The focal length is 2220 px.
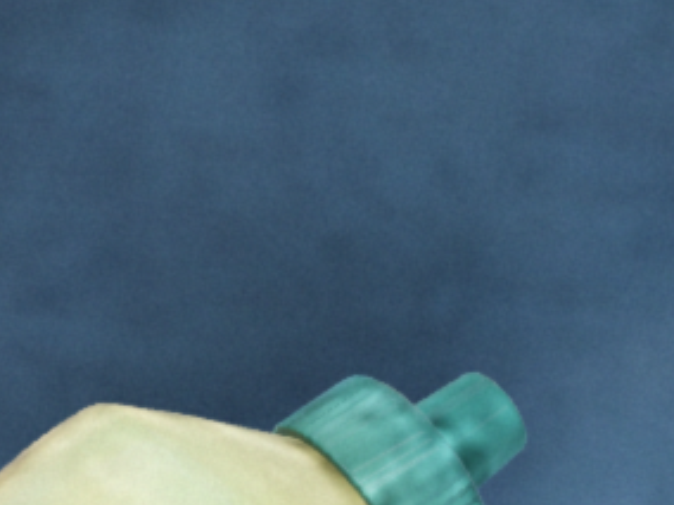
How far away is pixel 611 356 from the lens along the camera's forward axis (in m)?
0.331

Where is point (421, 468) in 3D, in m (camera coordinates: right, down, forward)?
(0.010, 0.026, 0.270)

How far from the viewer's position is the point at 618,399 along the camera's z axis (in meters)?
0.327

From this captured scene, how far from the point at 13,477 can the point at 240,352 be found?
73 millimetres

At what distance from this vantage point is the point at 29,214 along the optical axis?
33.9 centimetres

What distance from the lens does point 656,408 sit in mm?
327

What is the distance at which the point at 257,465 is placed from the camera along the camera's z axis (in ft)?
0.852

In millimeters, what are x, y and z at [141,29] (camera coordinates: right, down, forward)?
(-32, -36, 357)

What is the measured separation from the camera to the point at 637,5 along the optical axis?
1.191ft

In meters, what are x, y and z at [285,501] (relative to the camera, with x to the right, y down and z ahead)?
(-0.006, 0.029, 0.256)

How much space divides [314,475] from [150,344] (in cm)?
6.9

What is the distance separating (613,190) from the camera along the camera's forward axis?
34.5 centimetres

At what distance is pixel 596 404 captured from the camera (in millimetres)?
327

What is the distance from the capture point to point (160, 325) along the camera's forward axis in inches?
13.00
